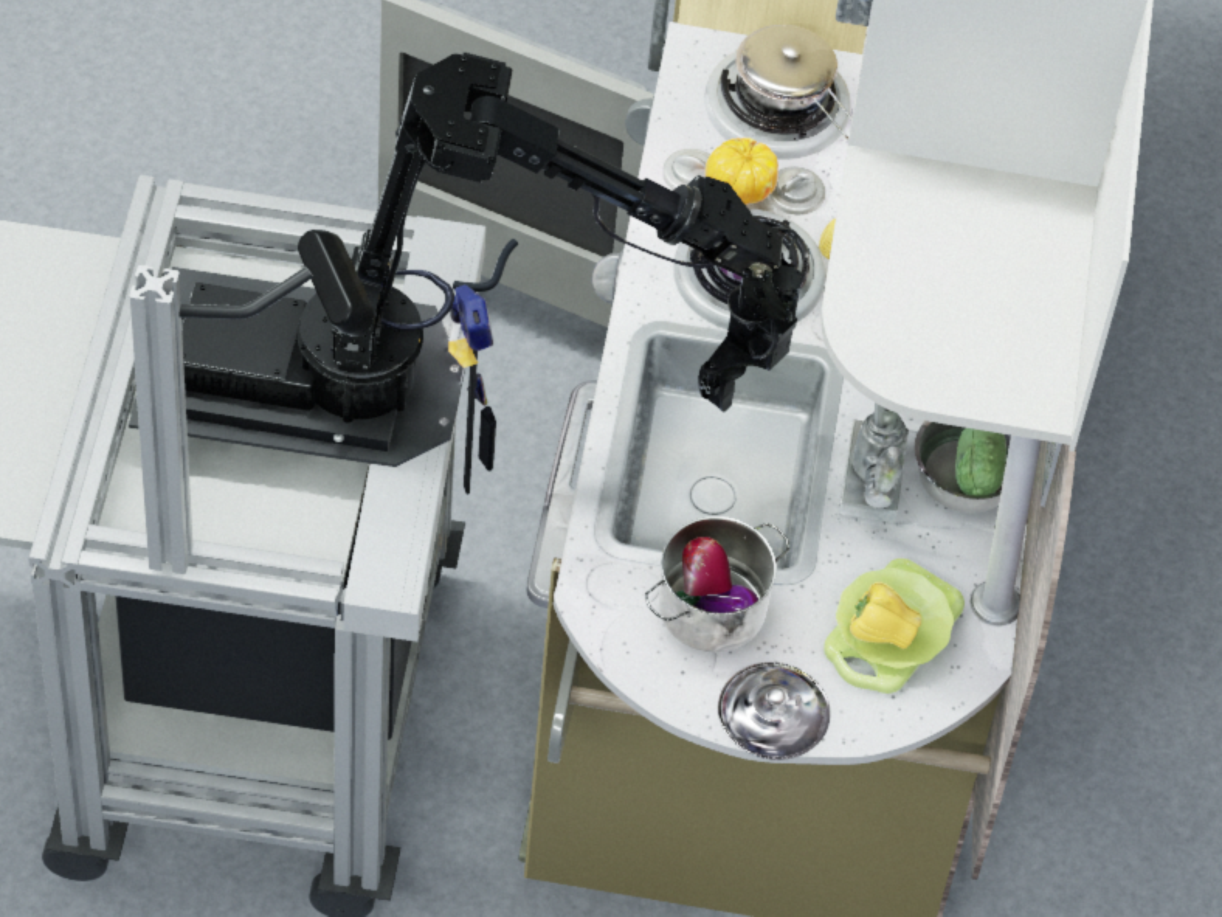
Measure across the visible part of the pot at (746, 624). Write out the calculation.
True size ≈ 11.0 cm
Opposite edges: (690, 646), (735, 519)
Size in pixels = √((735 − 690)² + (646 − 519)²) = 135 px
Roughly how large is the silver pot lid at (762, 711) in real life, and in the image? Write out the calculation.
True size ≈ 9.2 cm
Opposite edges: (718, 711), (830, 711)
Size in pixels = 830 − 718 = 112 px
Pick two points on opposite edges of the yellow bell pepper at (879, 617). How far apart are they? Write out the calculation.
True size ≈ 5.3 cm
Opposite edges: (857, 604), (913, 637)
Size in pixels = √((913 − 857)² + (637 − 604)²) = 65 px
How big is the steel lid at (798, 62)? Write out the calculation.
True size ≈ 8.8 cm
Opposite edges: (741, 62), (837, 62)
Size in pixels = 837 − 741 = 96 px
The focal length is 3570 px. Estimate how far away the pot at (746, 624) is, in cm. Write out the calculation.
Distance = focal length × true size ÷ size in pixels = 3570 × 11.0 ÷ 135 = 290.9 cm
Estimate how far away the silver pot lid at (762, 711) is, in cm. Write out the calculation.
Distance = focal length × true size ÷ size in pixels = 3570 × 9.2 ÷ 112 = 293.2 cm
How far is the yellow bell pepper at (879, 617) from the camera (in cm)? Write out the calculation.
Distance = focal length × true size ÷ size in pixels = 3570 × 5.3 ÷ 65 = 291.1 cm
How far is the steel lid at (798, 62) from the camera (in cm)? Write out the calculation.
Distance = focal length × true size ÷ size in pixels = 3570 × 8.8 ÷ 96 = 327.3 cm
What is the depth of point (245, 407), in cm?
297.5
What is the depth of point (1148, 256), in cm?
393.0
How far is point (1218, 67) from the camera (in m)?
4.11
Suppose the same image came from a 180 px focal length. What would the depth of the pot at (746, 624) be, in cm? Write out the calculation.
Distance = focal length × true size ÷ size in pixels = 180 × 11.0 ÷ 135 = 14.7 cm
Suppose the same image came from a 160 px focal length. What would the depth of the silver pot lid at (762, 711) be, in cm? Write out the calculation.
Distance = focal length × true size ÷ size in pixels = 160 × 9.2 ÷ 112 = 13.1 cm
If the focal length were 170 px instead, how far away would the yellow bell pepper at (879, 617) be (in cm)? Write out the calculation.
Distance = focal length × true size ÷ size in pixels = 170 × 5.3 ÷ 65 = 13.9 cm
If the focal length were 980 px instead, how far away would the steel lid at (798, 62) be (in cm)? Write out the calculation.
Distance = focal length × true size ÷ size in pixels = 980 × 8.8 ÷ 96 = 89.8 cm
